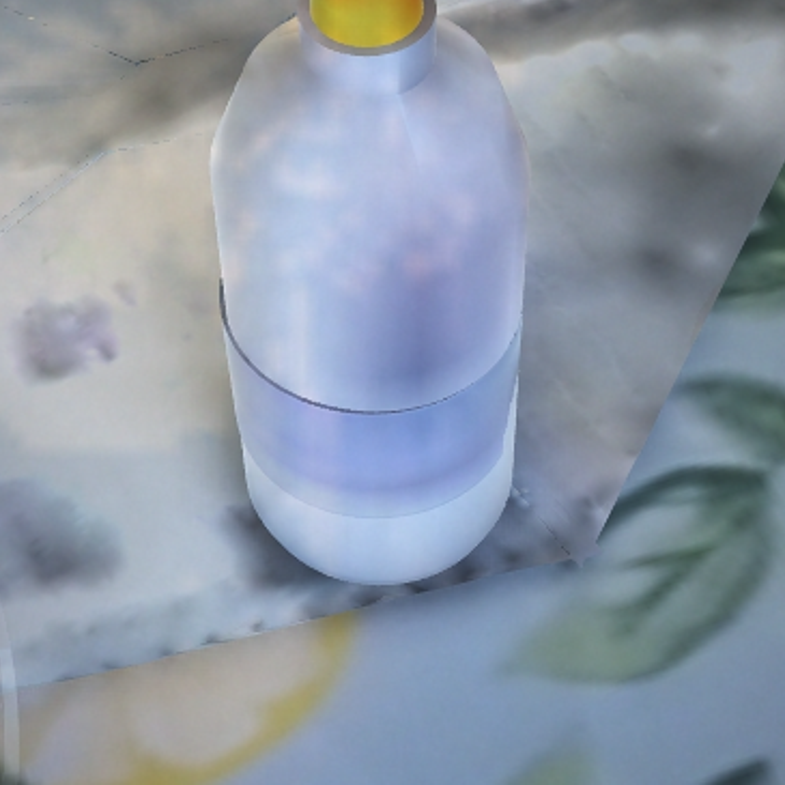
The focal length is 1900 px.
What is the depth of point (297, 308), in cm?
27.1
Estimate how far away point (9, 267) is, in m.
0.376
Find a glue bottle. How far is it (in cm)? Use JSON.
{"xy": [411, 138], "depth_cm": 25.3}
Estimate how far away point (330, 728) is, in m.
0.312
